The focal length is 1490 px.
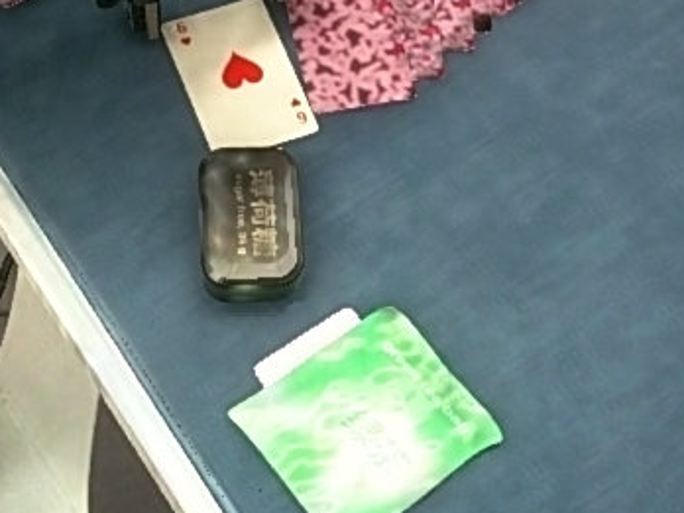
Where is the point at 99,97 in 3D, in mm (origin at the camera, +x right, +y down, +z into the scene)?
(-124, -81, 764)

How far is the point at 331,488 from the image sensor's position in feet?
2.265

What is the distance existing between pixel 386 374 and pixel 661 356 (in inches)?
5.47

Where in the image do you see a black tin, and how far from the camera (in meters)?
(256, 262), 0.709 meters

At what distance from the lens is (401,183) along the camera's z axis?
2.498ft

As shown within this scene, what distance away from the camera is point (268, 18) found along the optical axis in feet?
2.593

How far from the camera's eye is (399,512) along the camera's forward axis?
69.1cm

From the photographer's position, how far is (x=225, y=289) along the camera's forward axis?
707 millimetres

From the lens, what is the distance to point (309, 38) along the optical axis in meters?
0.788

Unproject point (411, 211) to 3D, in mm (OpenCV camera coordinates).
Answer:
(35, -23, 756)

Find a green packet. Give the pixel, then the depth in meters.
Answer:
(392, 437), 0.702 meters

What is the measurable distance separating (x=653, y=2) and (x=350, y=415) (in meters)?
0.298

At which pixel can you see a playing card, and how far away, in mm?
[246, 59], 779 mm

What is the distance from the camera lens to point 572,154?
2.552 ft

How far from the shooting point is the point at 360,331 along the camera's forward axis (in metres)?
0.723
